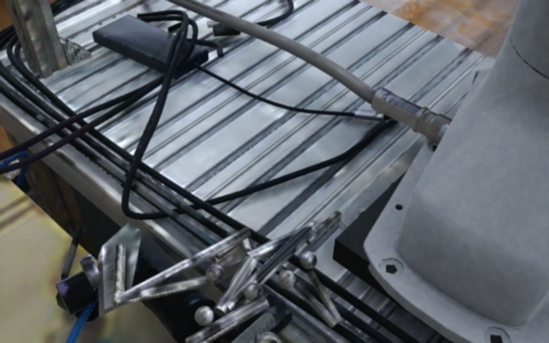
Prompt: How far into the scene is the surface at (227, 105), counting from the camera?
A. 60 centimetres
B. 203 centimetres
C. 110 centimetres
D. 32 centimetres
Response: A

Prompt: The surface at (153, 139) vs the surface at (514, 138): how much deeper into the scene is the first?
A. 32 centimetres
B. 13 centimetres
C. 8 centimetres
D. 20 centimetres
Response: D

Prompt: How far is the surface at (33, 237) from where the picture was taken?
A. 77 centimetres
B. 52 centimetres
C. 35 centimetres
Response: B

